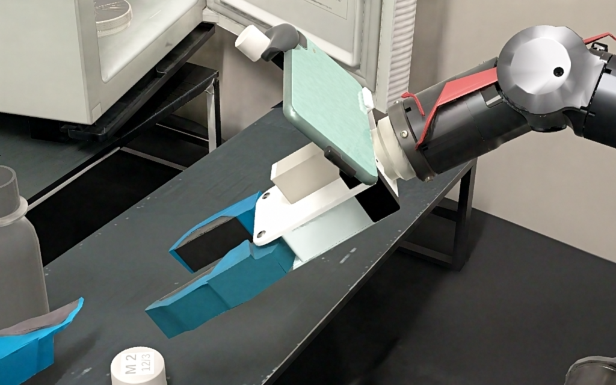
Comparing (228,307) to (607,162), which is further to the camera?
(607,162)

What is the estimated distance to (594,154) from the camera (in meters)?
1.068

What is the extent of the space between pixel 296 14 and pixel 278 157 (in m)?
0.175

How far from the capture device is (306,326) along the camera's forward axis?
0.770 m

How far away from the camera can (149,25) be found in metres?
1.097

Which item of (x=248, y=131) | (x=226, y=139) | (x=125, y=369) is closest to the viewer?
(x=125, y=369)

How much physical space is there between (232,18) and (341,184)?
0.593 m

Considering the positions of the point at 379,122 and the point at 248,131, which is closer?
the point at 379,122

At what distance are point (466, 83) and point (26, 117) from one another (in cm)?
62.9

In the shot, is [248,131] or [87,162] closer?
[87,162]

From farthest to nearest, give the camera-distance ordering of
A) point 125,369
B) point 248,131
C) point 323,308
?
point 248,131 → point 323,308 → point 125,369

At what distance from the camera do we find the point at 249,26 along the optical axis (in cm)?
61.8

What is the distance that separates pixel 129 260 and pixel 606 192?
0.571 m

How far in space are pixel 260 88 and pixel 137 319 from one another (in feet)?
1.854

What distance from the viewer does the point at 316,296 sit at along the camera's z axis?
0.804 m

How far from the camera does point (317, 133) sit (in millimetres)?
532

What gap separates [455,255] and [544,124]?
483mm

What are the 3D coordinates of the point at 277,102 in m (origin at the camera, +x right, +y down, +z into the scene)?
(-0.042, -0.124, 1.269)

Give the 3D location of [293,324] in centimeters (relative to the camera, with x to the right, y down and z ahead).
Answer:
(-1.2, 11.1, 77.2)

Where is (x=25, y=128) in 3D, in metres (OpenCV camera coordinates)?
(-0.318, -0.072, 1.038)

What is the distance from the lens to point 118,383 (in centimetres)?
67.7

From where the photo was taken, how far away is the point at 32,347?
2.180 feet

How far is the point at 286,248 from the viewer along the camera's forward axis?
63.3cm
